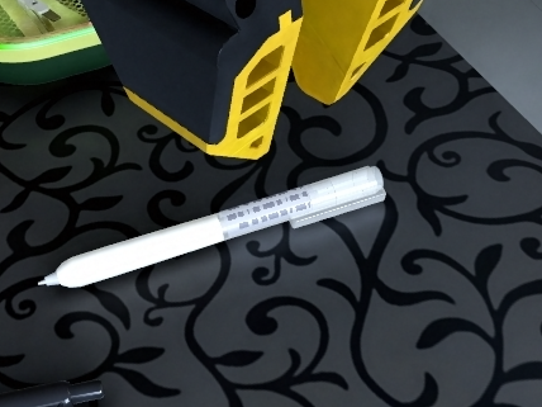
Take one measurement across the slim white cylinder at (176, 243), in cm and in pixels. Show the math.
Actual size ~ 13.8 cm
Endpoints: (41, 285), (383, 181)
Apparent size = sqrt((383 - 41)**2 + (285 - 181)**2) = 357 px
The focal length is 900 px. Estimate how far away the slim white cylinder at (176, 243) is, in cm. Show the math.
Distance = focal length * actual size / apparent size = 900 * 13.8 / 357 = 34.8 cm
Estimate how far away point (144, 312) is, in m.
0.33
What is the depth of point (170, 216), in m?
0.37
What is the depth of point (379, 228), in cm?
34.6
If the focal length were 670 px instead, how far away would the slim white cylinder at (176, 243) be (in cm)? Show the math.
Distance = focal length * actual size / apparent size = 670 * 13.8 / 357 = 25.9 cm
